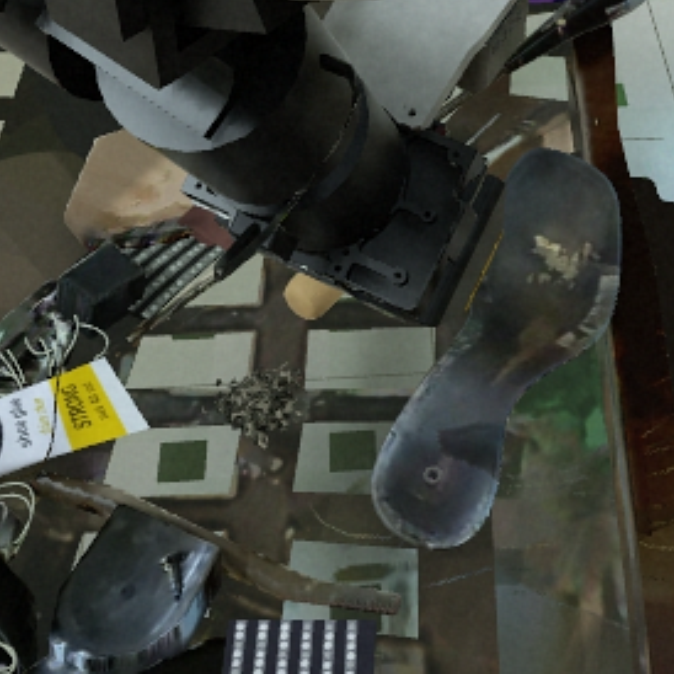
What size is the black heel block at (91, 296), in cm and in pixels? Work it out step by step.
Real span ~ 4.2 cm
Edges: (68, 319), (130, 258)
Apparent span = sqrt((130 - 68)**2 + (319 - 258)**2) = 87 px
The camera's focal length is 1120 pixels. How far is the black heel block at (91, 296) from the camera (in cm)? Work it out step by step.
Distance = focal length * real span / apparent span = 1120 * 4.2 / 87 = 54.1 cm
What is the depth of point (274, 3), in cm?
22.3
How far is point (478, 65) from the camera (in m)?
0.395
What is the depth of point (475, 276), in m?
0.430
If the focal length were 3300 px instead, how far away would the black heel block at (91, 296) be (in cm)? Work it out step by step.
Distance = focal length * real span / apparent span = 3300 * 4.2 / 87 = 159.3 cm
